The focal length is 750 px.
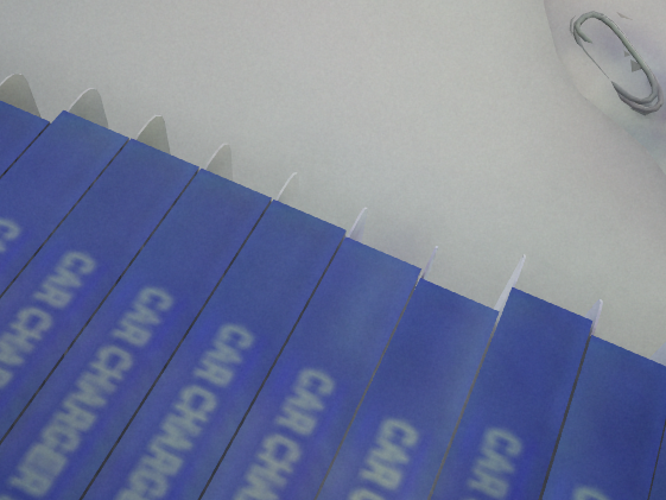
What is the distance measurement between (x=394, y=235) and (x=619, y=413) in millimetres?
143

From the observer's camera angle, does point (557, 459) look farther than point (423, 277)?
No

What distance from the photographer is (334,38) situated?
0.380 meters

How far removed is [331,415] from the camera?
0.614 feet

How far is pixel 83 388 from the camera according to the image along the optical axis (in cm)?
18.6

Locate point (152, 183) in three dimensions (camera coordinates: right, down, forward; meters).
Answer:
(-0.053, -0.020, 0.221)

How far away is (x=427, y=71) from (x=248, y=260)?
19.9cm

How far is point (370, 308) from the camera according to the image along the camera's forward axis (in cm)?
20.4

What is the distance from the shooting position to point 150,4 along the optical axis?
0.383 meters

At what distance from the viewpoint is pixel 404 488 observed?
0.178 m

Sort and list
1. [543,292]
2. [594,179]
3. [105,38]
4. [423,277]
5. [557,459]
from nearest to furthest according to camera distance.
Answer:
[557,459]
[423,277]
[543,292]
[594,179]
[105,38]

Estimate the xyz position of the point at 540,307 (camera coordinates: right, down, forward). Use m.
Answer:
(0.058, 0.016, 0.208)

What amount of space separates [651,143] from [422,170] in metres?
0.112

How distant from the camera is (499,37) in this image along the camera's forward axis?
389mm

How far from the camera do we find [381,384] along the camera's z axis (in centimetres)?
19.2

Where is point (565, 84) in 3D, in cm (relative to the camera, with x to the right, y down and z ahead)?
(11.6, -8.2, 37.4)

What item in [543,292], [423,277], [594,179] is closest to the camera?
[423,277]

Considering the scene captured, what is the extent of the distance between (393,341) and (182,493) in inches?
2.59

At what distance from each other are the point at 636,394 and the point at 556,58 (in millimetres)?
234

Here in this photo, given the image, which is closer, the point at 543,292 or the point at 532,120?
the point at 543,292

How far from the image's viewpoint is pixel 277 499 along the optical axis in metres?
0.175

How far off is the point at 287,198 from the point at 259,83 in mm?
143

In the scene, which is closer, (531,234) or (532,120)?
(531,234)
